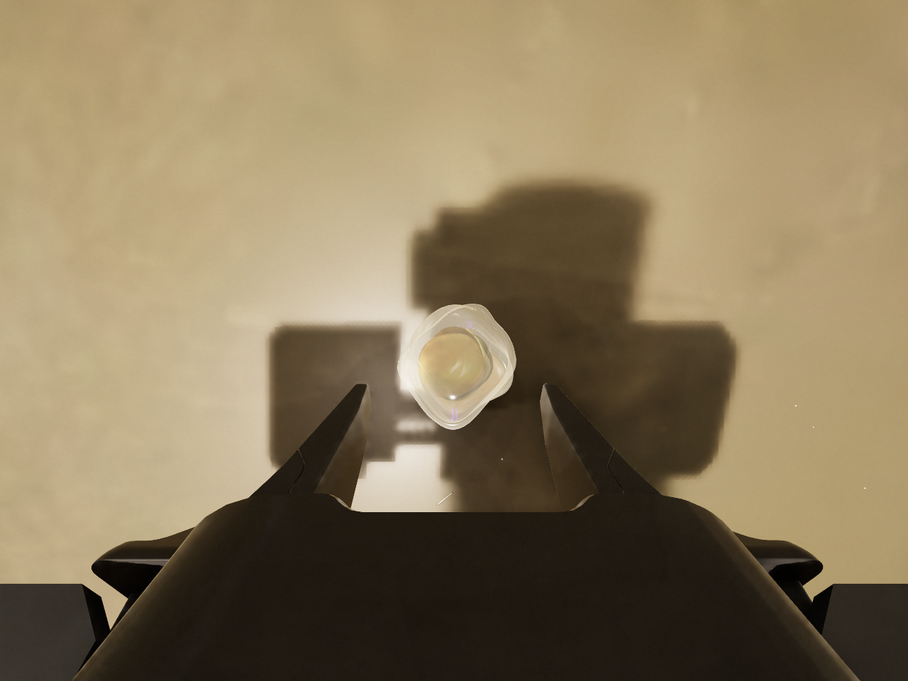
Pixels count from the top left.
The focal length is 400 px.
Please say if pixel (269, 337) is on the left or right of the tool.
Left
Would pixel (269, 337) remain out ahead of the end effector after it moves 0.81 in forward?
Yes
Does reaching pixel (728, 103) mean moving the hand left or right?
Right
